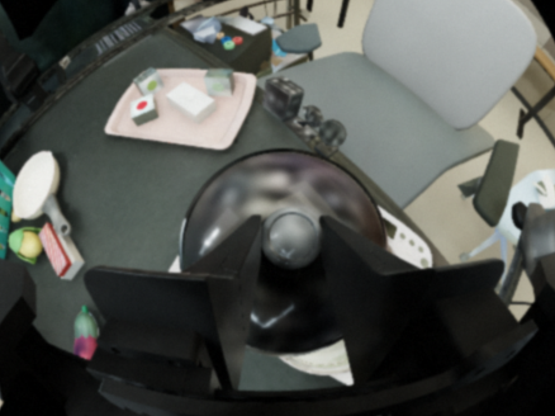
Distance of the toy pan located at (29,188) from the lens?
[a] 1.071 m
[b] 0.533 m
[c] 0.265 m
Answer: [c]
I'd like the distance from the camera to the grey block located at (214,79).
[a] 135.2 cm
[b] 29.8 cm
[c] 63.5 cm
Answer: [b]
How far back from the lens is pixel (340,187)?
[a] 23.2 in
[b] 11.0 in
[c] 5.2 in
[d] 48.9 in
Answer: [c]
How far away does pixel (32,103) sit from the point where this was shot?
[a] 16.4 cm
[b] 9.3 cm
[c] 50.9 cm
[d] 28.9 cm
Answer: [d]
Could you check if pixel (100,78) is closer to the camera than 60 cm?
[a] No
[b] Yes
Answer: [b]
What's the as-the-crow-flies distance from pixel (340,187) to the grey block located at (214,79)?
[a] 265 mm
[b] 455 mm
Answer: [a]
